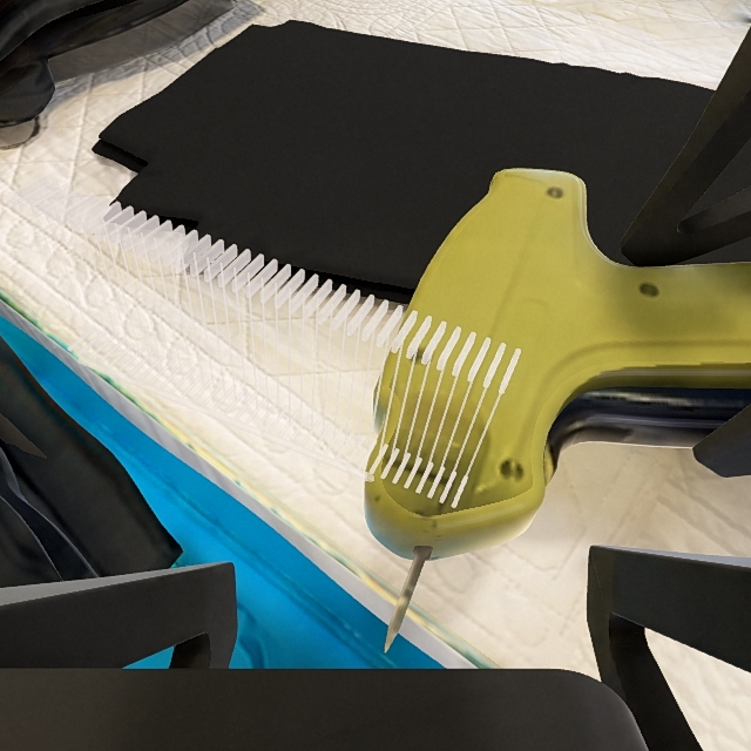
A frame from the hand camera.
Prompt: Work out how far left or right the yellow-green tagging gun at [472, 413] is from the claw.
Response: Right: 1.3 cm

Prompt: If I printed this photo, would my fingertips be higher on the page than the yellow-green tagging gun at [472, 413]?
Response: No

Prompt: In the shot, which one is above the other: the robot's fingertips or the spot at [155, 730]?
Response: The robot's fingertips

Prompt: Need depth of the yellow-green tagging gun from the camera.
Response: 15.3 cm

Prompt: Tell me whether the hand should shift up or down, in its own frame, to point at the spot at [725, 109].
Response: Up

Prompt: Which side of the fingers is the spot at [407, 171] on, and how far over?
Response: Left: 0.9 cm

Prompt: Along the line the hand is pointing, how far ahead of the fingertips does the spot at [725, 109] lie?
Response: 5.4 cm

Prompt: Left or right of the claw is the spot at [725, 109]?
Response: Right

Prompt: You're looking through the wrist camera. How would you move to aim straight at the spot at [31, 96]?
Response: Left: 21.3 cm, up: 14.6 cm

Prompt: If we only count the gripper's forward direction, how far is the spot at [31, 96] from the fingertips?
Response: 27.4 cm

